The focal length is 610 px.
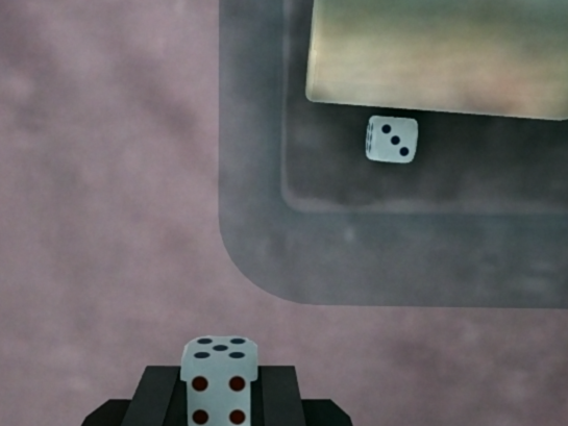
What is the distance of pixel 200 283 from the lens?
172 mm

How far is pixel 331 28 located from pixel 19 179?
0.311 feet

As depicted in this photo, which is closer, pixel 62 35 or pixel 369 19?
pixel 369 19

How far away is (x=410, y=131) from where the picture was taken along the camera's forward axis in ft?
0.50

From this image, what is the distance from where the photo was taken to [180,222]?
0.553 feet

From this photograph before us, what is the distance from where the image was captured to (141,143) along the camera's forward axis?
164mm

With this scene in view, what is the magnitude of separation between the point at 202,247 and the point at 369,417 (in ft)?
0.23

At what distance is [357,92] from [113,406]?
0.281 feet

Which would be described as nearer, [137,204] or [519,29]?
[519,29]

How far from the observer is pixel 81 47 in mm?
159

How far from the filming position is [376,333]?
0.18m

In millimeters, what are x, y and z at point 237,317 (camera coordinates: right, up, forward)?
(-13, -30, 174)

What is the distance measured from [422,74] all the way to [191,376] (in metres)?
0.08

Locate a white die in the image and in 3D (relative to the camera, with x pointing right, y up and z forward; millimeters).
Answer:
(217, 402), at (-9, -27, 86)

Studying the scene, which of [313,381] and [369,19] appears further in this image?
[313,381]

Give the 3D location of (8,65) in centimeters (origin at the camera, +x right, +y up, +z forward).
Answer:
(-7.3, 3.9, 15.8)

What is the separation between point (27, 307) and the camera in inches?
6.78

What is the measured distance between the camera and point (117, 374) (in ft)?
0.58
